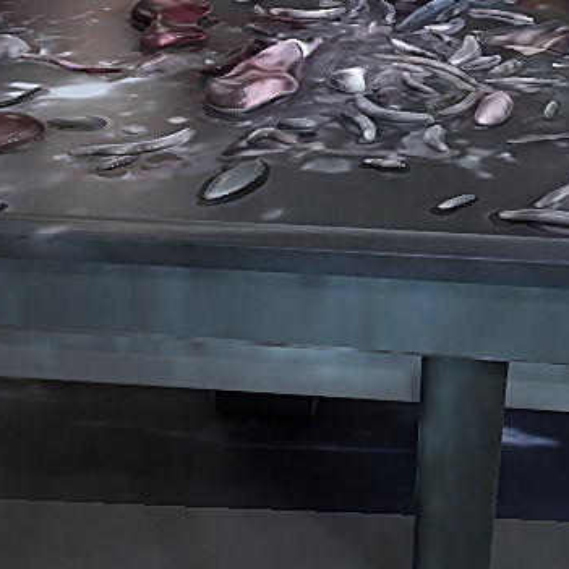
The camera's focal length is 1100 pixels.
Prompt: Looking at this photo, is the dark red organ seen at (183, 15) farther from the camera than pixel (375, 372)? Write 1 for yes and 0 for no.
Response: 1

Prompt: Guess how far pixel (240, 183) is from the lens. Measure in cm. Just the number.
Response: 51.5

Prompt: Pixel (268, 380) vs pixel (477, 47): is the first one nearer the camera? Write 1 for yes and 0 for no.
Response: 1

Prompt: Estimate the distance from the camera to pixel (222, 388). Measure in cm. Just the number.
Response: 48.5

Prompt: Depth reading at pixel (289, 70)? Measure in cm. Just the number.
Response: 62.6

Prompt: how far is it pixel (115, 164) to the dark red organ seen at (183, 15)
Measure in cm. Just the number.
Response: 20.8

